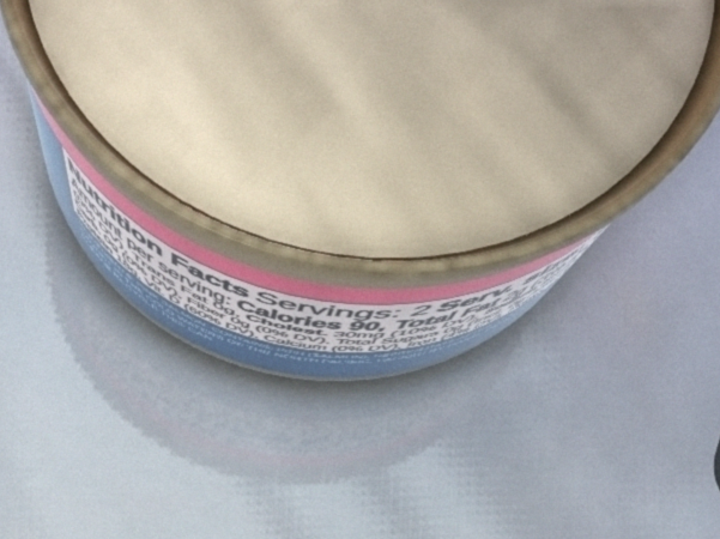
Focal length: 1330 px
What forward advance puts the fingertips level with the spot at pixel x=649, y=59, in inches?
2.8 inches more.

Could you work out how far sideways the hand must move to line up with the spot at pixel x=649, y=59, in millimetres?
53 millimetres right to line up with the spot at pixel x=649, y=59.

